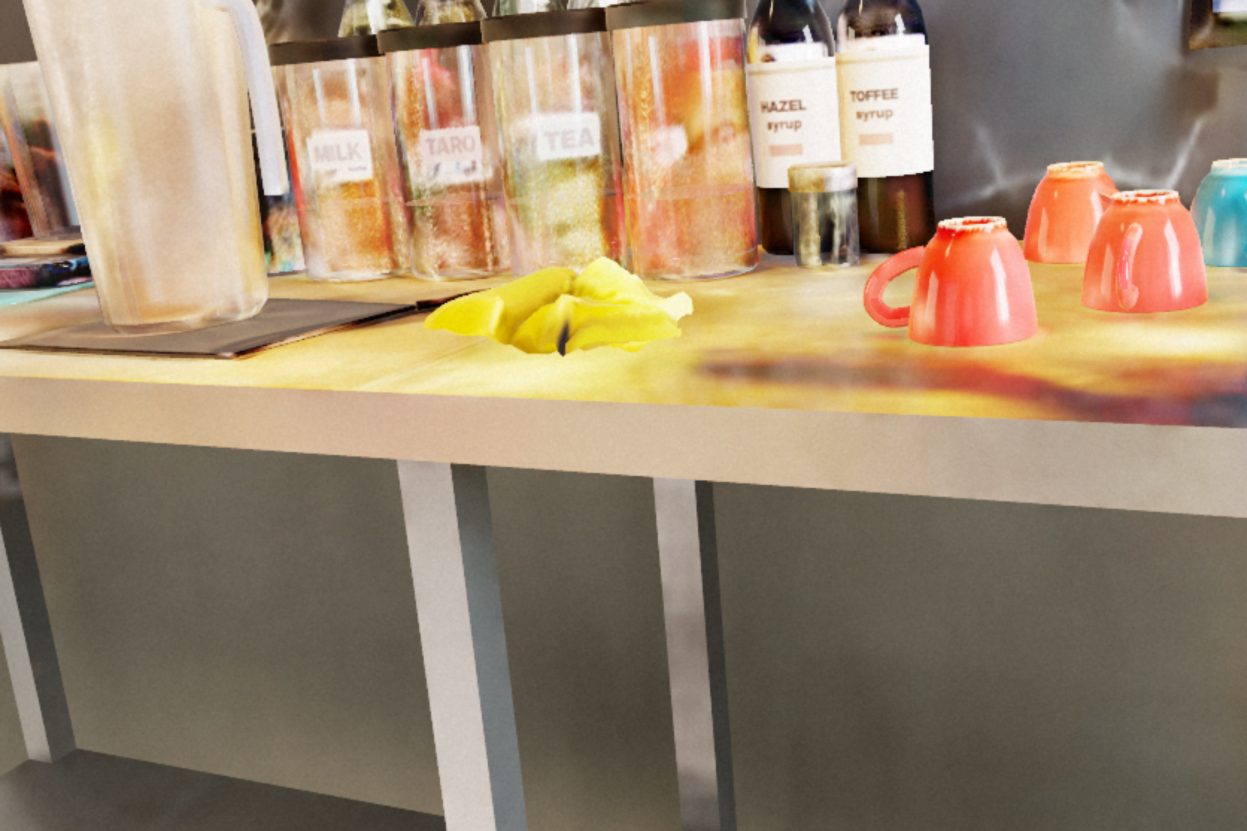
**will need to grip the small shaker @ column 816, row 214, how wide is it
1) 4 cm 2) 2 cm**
1)

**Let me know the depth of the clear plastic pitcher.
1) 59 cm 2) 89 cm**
2)

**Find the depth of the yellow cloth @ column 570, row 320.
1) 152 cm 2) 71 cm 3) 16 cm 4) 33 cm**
2)

